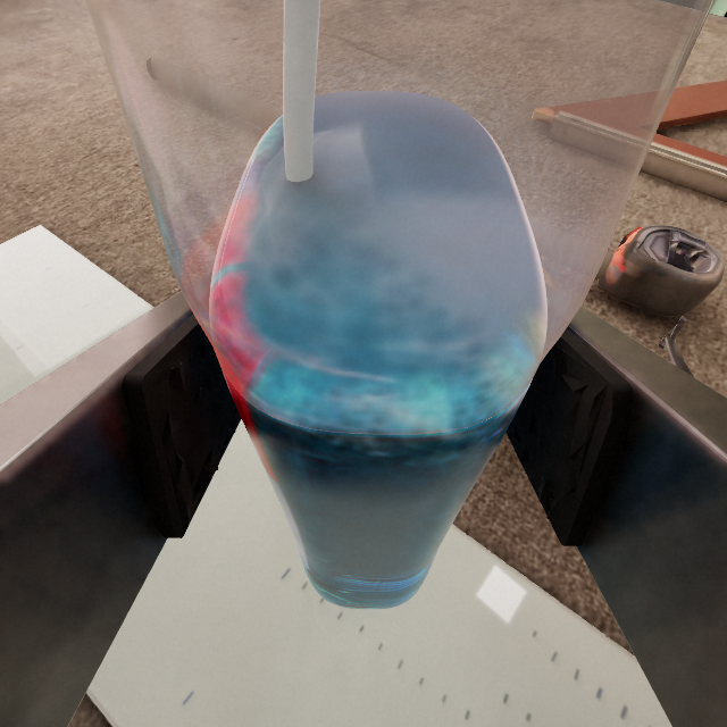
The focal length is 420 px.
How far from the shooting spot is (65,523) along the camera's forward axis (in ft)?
0.111

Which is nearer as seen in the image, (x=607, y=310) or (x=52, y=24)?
(x=607, y=310)

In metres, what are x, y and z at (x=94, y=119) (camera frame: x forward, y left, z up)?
(0.420, 0.268, 0.243)

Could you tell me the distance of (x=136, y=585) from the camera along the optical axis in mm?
45

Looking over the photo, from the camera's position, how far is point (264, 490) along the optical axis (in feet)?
0.691

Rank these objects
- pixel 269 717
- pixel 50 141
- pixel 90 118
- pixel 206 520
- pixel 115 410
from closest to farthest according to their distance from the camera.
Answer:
pixel 115 410 < pixel 269 717 < pixel 206 520 < pixel 50 141 < pixel 90 118

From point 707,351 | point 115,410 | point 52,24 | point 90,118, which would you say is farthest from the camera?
point 52,24

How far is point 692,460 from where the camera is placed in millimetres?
33

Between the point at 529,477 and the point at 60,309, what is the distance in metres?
0.307

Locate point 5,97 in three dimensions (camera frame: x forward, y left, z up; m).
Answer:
(0.437, 0.372, 0.277)

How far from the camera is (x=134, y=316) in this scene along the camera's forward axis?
0.271 metres

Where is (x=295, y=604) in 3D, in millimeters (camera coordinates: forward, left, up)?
(183, 29, -105)

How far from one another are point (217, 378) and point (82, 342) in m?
0.247

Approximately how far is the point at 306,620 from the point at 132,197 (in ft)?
1.135

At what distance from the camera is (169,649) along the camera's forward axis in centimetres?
17.1

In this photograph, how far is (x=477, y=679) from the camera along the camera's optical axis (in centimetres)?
17.1

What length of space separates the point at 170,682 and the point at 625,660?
0.611ft

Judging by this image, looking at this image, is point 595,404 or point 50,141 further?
point 50,141

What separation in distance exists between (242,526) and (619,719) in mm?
174

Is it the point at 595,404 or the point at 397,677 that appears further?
the point at 397,677

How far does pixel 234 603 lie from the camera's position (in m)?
0.182

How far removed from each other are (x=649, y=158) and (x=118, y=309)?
485 millimetres

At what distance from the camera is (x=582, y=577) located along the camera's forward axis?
0.200 metres
